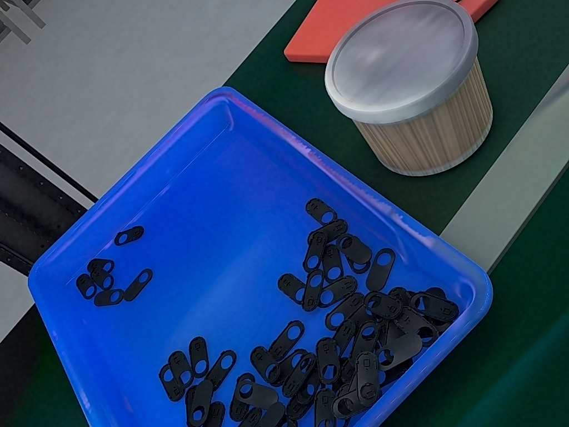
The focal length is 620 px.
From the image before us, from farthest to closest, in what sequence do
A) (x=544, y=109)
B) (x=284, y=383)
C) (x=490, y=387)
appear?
(x=544, y=109) > (x=284, y=383) > (x=490, y=387)

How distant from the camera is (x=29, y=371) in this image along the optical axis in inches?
20.91

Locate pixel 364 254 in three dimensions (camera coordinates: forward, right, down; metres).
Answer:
(0.422, 0.054, 0.028)

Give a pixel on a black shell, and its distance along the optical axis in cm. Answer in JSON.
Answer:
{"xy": [99, 298], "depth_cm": 52.8}

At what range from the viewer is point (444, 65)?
1.245 ft

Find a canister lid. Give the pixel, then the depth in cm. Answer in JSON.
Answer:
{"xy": [374, 77], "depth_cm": 40.4}

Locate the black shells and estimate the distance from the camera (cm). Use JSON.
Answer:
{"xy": [354, 299], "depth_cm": 41.0}

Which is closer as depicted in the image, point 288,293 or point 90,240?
point 288,293

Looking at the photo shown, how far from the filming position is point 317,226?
46.1 cm

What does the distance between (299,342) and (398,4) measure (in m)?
0.24

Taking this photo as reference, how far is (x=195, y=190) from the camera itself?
549mm

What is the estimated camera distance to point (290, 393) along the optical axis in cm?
38.8

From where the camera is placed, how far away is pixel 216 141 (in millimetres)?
571

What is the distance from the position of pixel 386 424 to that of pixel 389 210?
0.13 meters

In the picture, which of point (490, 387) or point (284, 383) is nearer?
point (490, 387)

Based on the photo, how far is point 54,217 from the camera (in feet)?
3.30

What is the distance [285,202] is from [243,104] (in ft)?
0.34

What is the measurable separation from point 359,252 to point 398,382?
108 mm

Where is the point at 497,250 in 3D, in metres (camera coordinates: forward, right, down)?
(0.386, 0.132, 0.023)

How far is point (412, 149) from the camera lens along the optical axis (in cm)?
41.4
